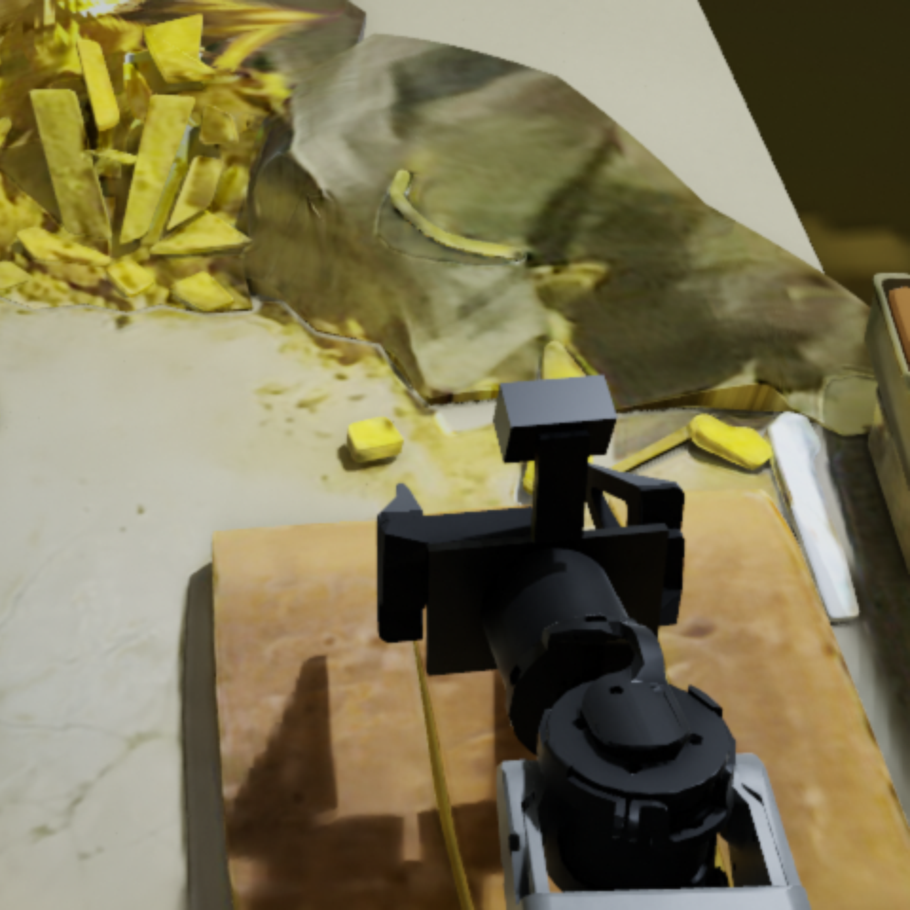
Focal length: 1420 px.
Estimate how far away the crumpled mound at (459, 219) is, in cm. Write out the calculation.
Actual size ≈ 37.5 cm
Opposite edges: (277, 104), (763, 411)
Size in the image = √((763 - 277)² + (411 - 104)²) = 575 px
Distance from the camera = focal length × actual size / size in the image = 1420 × 37.5 / 575 = 92.6 cm
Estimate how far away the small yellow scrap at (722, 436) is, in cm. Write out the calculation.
Actual size ≈ 5.2 cm
Opposite edges: (690, 421), (769, 458)
Size in the image = √((769 - 690)² + (458 - 421)²) = 87 px
Distance from the camera = focal length × actual size / size in the image = 1420 × 5.2 / 87 = 84.9 cm
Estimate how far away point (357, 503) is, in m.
0.848
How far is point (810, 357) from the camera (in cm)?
89.3
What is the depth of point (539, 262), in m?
0.908
